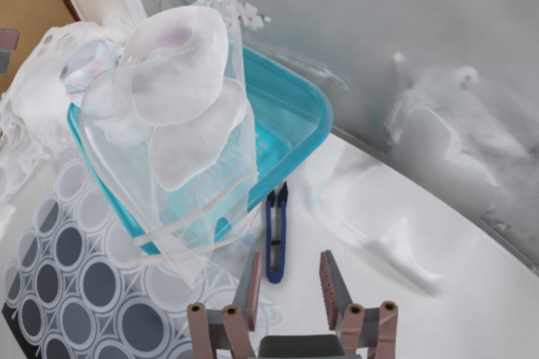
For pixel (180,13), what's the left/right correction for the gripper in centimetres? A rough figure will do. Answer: 8 centimeters left
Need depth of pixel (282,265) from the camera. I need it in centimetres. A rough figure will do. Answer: Approx. 24 centimeters
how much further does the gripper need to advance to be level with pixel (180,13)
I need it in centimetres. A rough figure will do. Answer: Approx. 4 centimeters
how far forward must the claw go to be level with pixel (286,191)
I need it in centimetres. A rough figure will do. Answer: Approx. 10 centimeters
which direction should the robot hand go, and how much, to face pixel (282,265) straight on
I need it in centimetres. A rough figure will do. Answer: 1 centimeter left; 4 centimeters down
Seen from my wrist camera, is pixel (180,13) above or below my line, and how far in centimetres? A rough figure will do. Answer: 18 centimeters up
